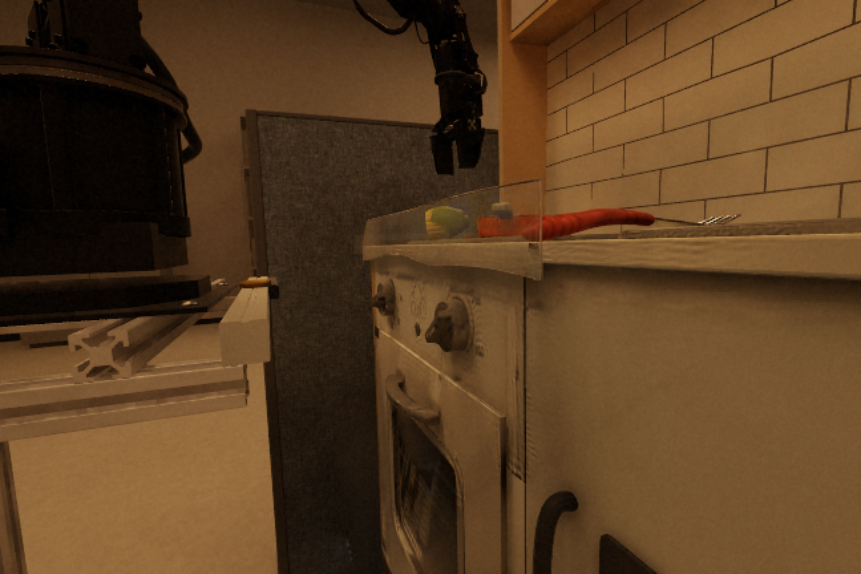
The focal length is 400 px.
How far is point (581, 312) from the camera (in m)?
0.187
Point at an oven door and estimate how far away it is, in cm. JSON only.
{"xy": [424, 518], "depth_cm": 42.2}
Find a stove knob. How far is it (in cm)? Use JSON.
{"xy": [448, 314], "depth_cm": 29.3}
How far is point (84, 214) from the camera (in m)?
0.196
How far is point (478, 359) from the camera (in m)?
0.284
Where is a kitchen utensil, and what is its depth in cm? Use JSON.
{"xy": [566, 225], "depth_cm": 23.0}
